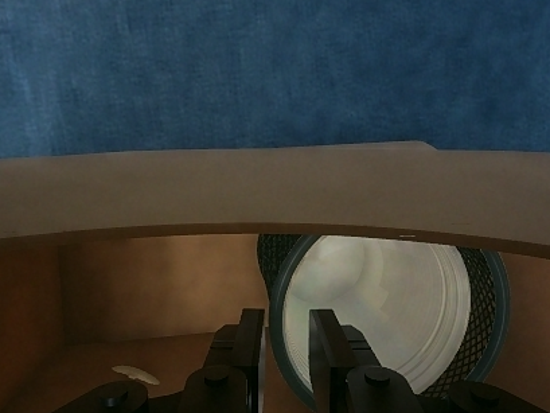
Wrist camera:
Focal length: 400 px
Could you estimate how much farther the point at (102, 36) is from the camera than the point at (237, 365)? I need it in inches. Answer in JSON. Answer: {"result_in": 5}
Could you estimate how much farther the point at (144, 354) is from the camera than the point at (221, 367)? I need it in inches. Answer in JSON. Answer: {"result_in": 5}
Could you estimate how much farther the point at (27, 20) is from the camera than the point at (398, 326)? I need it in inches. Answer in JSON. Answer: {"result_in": 1}
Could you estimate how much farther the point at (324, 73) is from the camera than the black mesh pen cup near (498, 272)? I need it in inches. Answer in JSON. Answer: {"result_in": 3}
